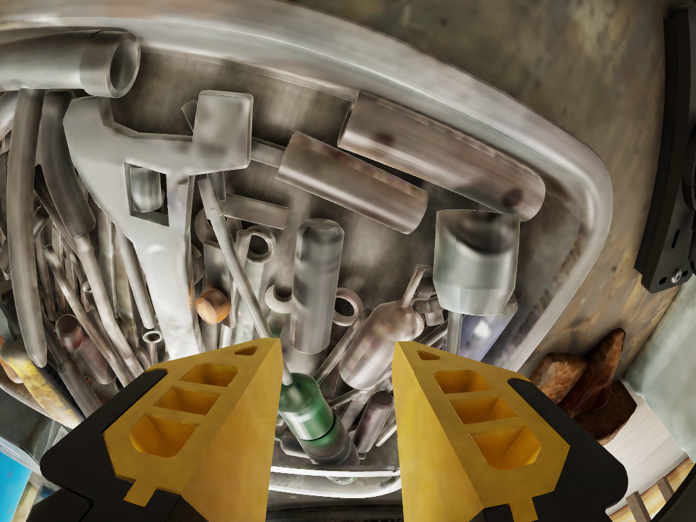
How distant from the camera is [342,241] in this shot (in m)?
0.140

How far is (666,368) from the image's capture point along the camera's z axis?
20.5 cm

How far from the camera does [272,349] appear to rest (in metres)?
0.083

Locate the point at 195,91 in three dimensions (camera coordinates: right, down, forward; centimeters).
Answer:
(-6.4, -7.2, 11.7)

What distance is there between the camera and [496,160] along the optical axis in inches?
4.67

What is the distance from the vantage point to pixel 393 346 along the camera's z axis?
0.135 meters

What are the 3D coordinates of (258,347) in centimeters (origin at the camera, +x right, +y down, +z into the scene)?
(-2.3, 2.2, 8.2)

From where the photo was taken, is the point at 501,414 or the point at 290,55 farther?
the point at 290,55

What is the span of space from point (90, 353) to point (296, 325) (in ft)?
0.488

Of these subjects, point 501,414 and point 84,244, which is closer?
point 501,414

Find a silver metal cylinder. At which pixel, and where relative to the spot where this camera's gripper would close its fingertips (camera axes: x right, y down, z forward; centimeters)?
(471,270), offset (4.9, -2.3, 2.3)

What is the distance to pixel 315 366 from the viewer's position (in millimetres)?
198

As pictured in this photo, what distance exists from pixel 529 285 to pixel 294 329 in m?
0.117

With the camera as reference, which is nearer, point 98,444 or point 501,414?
point 98,444

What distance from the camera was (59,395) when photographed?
0.483ft

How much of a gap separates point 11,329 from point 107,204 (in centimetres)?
12.4

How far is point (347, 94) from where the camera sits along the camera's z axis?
12.1 cm

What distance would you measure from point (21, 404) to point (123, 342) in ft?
0.789
